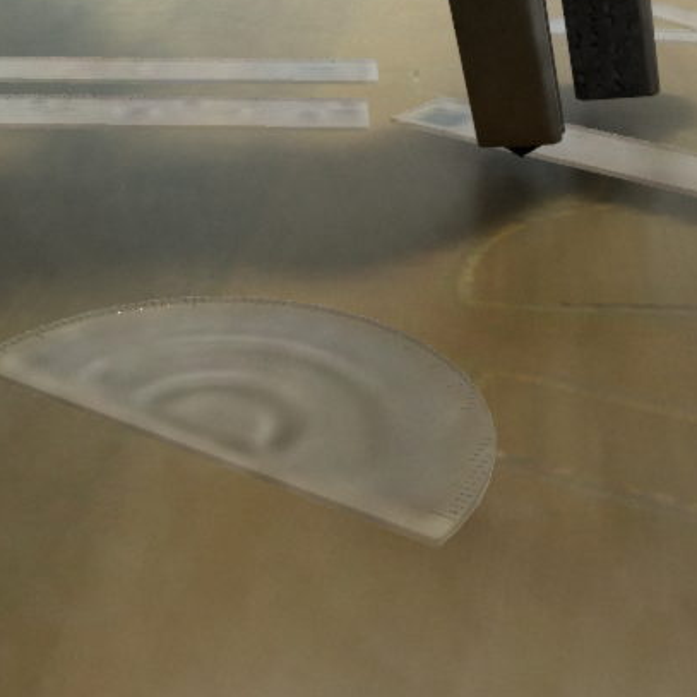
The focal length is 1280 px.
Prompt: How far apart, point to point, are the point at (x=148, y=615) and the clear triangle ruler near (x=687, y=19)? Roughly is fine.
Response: 38 cm

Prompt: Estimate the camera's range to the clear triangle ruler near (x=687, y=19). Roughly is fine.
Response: 49 cm

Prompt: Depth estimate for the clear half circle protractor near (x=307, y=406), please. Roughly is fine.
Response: 23 cm

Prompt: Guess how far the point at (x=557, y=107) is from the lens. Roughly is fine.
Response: 34 cm

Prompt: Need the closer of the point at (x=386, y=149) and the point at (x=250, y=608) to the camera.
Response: the point at (x=250, y=608)

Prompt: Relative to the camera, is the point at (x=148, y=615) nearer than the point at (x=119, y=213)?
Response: yes

